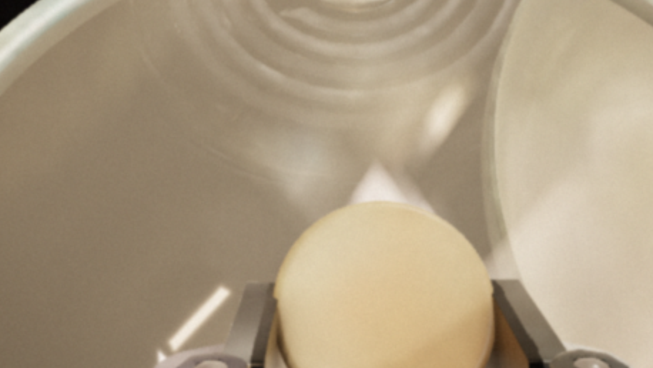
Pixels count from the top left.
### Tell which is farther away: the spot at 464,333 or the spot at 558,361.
spot at 464,333

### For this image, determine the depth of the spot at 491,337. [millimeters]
131

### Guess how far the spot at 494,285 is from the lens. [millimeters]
138

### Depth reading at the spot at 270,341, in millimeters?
119

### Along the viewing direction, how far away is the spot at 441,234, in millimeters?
138

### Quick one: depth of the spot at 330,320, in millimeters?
132

